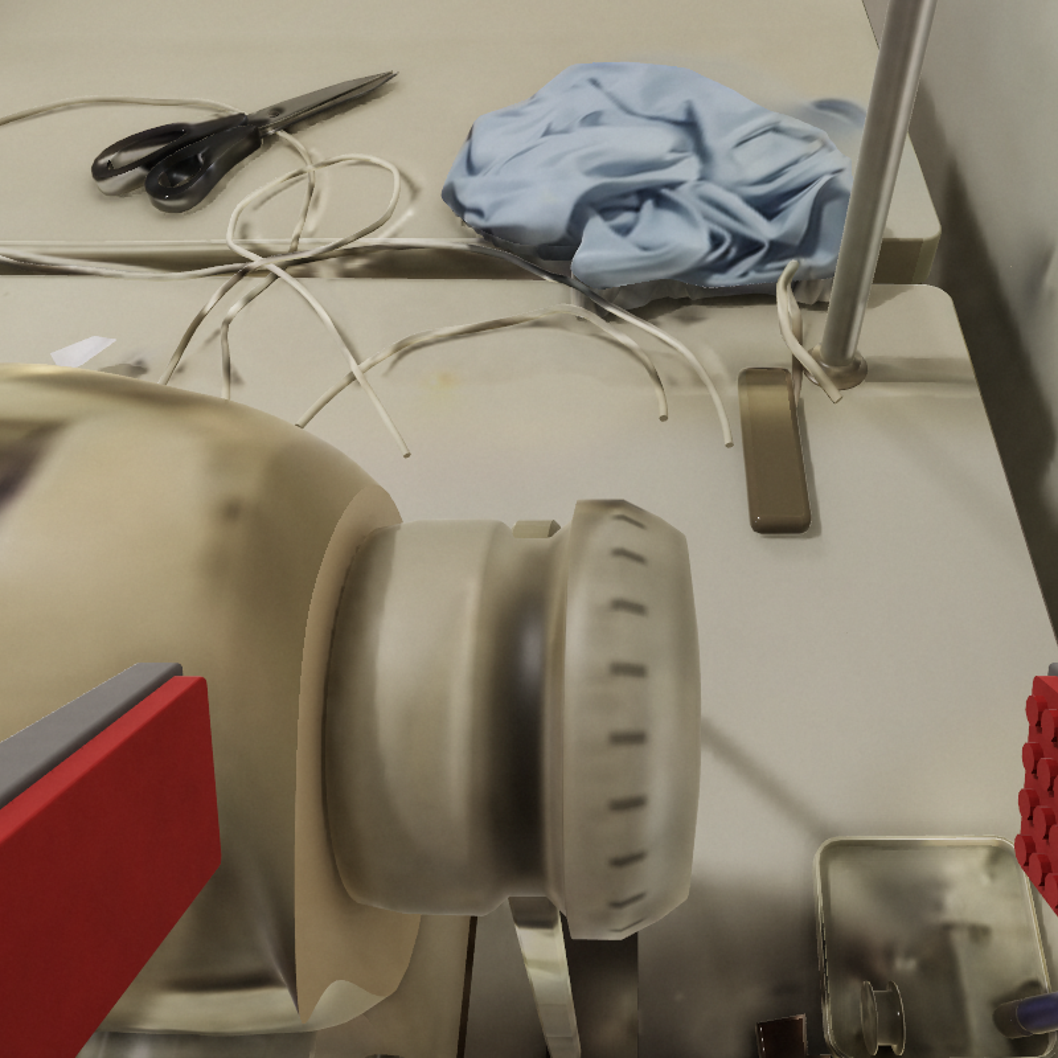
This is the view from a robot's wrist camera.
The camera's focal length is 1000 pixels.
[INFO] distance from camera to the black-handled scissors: 24 inches.
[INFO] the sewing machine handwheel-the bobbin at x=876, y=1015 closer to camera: The sewing machine handwheel.
